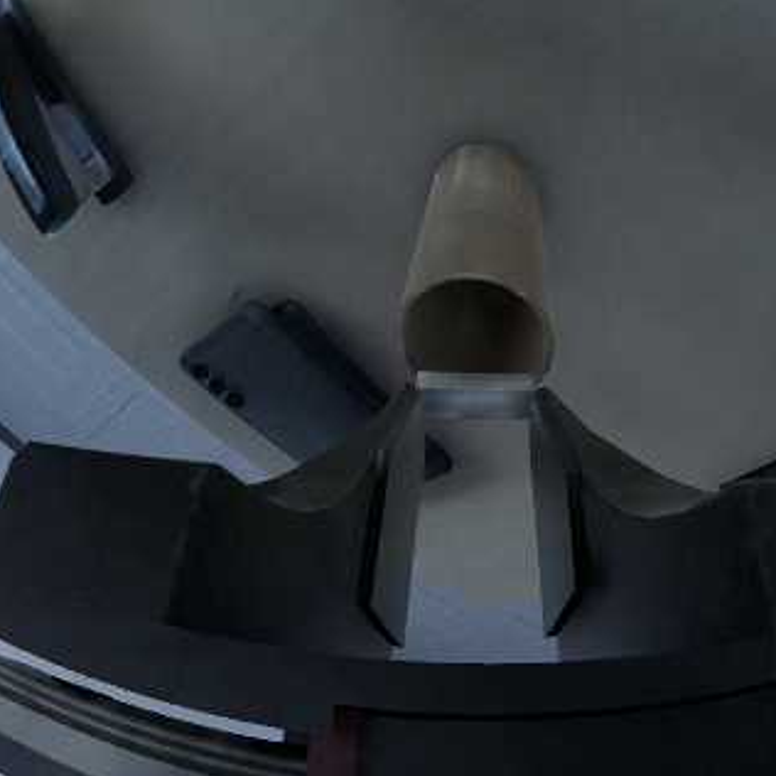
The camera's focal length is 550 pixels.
Input: Along the approach direction, how far must the gripper still advance to reach the dark phone at (322, 337)? A rough figure will do.
Output: About 4 in, forward only.
Input: Align with the beige pen pot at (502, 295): left or right?
Output: Hmm, right.
Input: Which direction and how far sideways to align the fingertips with the dark phone at (322, 337)? A rough figure will do.
Output: 3 in left.
Input: lateral offset of the black stapler at (20, 109) from the gripper fingers? A rough figure will do.
Output: Roughly 8 in left for the black stapler at (20, 109).
